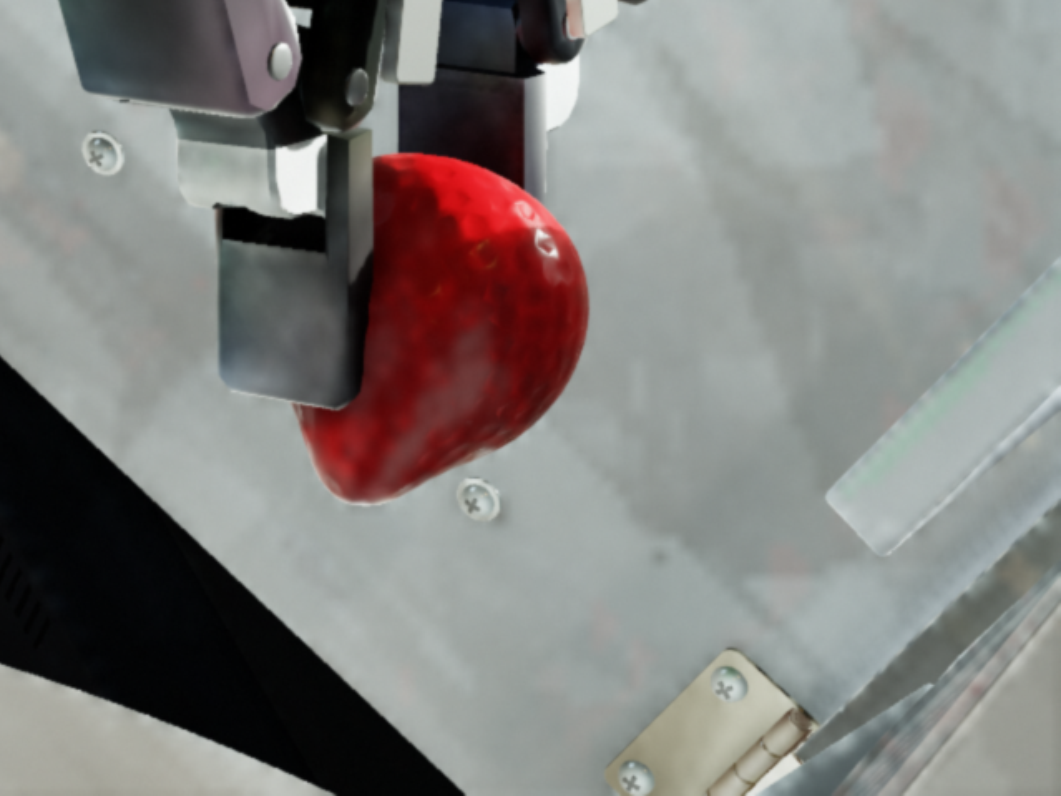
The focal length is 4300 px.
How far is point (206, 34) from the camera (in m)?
0.532
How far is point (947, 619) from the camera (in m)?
0.760
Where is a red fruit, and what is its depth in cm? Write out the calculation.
Pixel: (513, 309)
Edges: (393, 500), (503, 177)
Apparent size = √((503 - 393)² + (500 - 177)²) = 341 px
Physical size ≈ 4.6 cm
Distance = focal length × physical size / apparent size = 4300 × 4.6 / 341 = 58.0 cm
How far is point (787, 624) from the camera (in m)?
0.792
